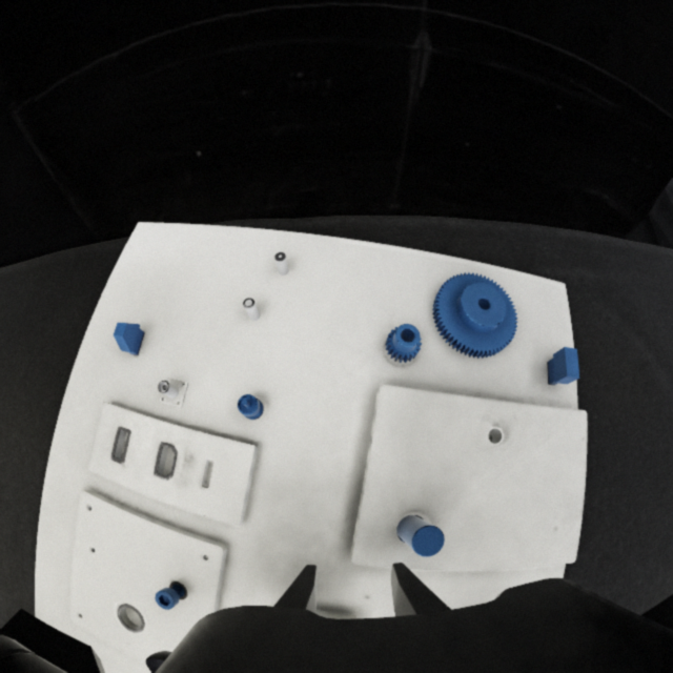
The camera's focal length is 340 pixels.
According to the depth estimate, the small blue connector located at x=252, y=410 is 190 millimetres from the camera.
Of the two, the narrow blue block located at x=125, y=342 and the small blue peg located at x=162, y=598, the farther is the narrow blue block.
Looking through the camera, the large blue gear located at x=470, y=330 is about 213 millimetres away.
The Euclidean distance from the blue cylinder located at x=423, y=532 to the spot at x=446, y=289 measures 157 millimetres.
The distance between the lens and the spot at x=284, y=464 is 190 millimetres.
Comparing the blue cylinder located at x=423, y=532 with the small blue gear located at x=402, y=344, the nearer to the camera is the blue cylinder.
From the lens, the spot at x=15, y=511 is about 167 millimetres away.
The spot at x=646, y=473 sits 182 millimetres from the camera.
